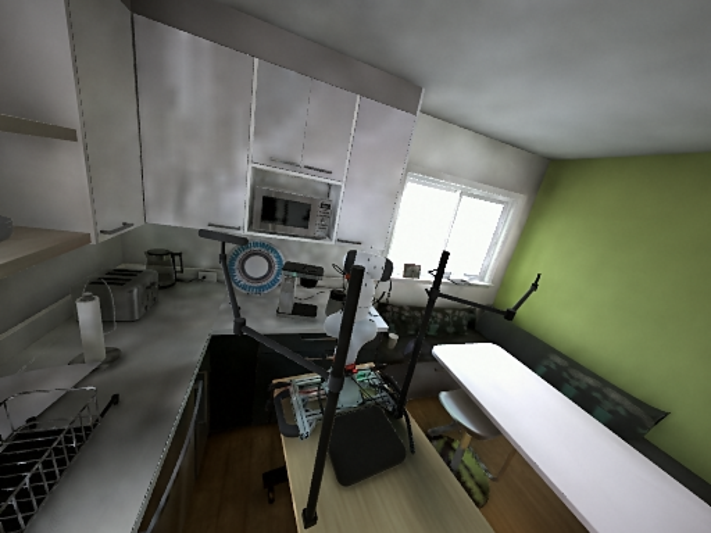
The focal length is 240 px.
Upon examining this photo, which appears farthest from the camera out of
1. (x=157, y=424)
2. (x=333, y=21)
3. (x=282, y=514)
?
(x=282, y=514)

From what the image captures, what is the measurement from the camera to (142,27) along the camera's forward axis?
1.063m

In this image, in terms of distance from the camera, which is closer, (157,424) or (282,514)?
(157,424)

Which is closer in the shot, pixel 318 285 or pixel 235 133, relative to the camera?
pixel 235 133

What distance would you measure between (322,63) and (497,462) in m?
3.034

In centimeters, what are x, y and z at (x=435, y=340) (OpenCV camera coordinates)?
(81.0, 75.4, 242.4)

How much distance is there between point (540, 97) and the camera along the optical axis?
135.9cm

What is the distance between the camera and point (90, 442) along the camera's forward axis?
2.409 ft

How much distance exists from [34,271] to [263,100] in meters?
1.298

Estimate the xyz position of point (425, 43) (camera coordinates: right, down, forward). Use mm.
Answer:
(324, -1029, 1104)

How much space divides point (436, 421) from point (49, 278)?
273.9 centimetres

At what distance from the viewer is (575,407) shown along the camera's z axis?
61.98 inches

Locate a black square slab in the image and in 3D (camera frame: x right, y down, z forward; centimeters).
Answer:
(371, 453), at (6.2, 72.2, 92.4)

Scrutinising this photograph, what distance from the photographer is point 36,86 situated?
764mm

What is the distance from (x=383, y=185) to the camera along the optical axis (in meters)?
1.655

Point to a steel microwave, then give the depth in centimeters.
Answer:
(283, 203), 150.0 centimeters

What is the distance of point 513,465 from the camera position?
6.223ft

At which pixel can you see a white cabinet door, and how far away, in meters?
[111, 28], 0.931 meters

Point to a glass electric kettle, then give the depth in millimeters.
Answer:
[159, 263], 1558 millimeters

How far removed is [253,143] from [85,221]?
81.2 centimetres

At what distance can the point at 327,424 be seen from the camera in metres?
0.616
